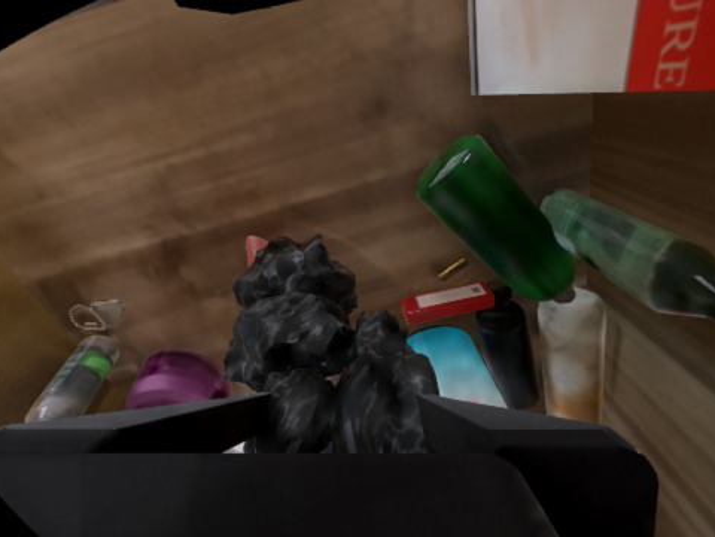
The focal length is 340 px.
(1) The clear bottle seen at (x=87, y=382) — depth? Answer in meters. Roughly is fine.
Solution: Judging by eye, the clear bottle seen at (x=87, y=382) is 0.22 meters from the camera.
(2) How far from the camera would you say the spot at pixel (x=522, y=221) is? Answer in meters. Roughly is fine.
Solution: The depth of the spot at pixel (x=522, y=221) is 0.19 meters.
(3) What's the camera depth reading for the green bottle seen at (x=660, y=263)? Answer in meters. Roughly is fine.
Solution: The estimated depth of the green bottle seen at (x=660, y=263) from the camera is 0.13 meters.
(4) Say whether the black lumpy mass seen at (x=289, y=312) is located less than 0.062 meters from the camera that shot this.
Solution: no
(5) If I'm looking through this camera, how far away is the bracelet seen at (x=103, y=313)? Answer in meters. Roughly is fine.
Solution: The depth of the bracelet seen at (x=103, y=313) is 0.24 meters.
